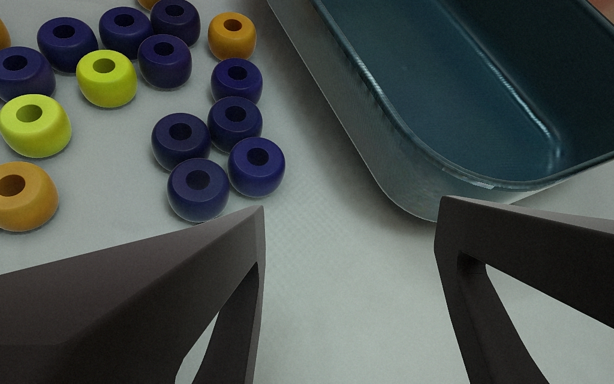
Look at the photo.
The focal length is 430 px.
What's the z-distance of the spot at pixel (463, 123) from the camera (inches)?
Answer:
Around 10.4 in.
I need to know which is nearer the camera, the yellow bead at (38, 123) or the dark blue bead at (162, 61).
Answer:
The yellow bead.
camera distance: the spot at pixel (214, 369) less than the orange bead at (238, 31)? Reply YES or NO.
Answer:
YES.
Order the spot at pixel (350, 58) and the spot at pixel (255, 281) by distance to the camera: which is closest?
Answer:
The spot at pixel (255, 281).
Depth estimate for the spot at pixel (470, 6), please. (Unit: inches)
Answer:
Around 12.2 in.
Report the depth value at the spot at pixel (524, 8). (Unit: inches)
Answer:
Around 10.9 in.
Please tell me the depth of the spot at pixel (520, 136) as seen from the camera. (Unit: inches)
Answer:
Around 10.5 in.
